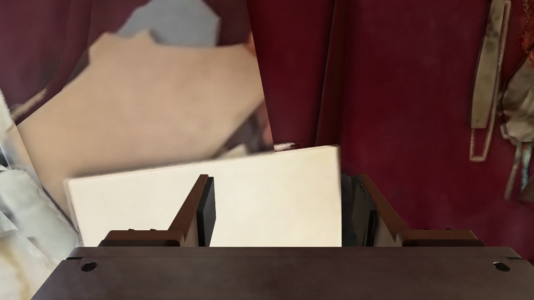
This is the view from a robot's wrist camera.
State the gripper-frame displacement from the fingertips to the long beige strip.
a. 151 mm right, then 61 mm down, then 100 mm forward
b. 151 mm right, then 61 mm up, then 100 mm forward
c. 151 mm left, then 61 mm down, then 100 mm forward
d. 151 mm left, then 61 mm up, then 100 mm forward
b.
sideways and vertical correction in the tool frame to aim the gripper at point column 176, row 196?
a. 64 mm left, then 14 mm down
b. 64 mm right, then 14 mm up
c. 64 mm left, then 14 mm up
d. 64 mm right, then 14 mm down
a.
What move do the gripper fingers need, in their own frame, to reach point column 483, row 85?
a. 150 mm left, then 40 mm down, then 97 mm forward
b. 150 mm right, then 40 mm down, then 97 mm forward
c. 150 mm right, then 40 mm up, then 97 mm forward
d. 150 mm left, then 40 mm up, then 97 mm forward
c.
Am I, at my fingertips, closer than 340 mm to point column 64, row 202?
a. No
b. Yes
b.
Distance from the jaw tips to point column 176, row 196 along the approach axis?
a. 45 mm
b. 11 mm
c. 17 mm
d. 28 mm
d.
